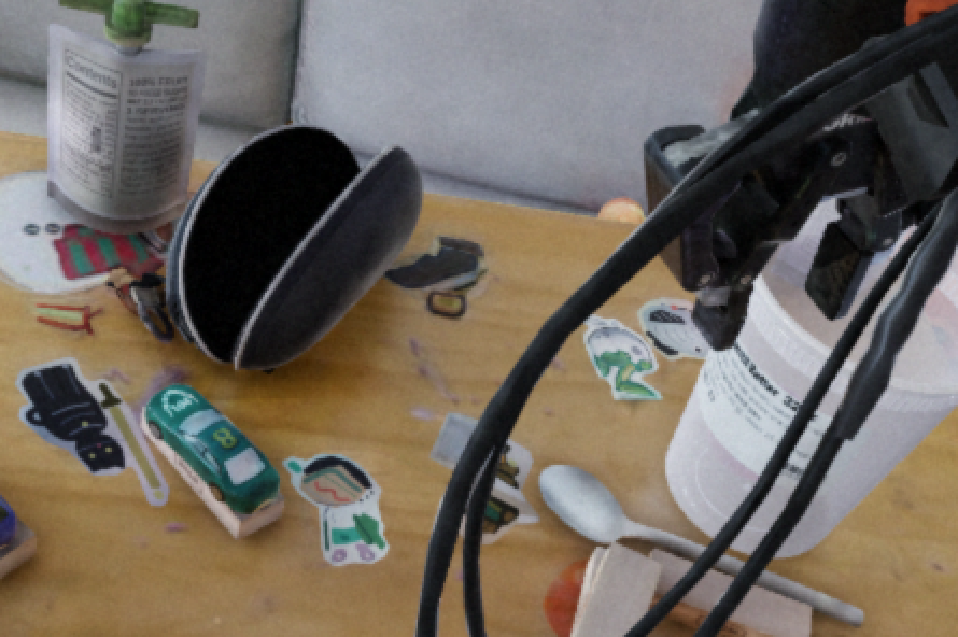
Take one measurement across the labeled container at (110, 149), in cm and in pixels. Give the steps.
Physical size ≈ 7.3 cm
Edges: (47, 123), (193, 144)
Size in the image = √((193 − 47)² + (144 − 123)²) = 148 px
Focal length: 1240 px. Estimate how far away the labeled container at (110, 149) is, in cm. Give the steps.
Distance = focal length × physical size ÷ size in the image = 1240 × 7.3 ÷ 148 = 61.2 cm
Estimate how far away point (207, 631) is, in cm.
50.9
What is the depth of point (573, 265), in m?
0.71
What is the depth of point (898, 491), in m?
0.64
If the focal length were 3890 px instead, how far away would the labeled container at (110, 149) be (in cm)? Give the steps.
Distance = focal length × physical size ÷ size in the image = 3890 × 7.3 ÷ 148 = 191.9 cm
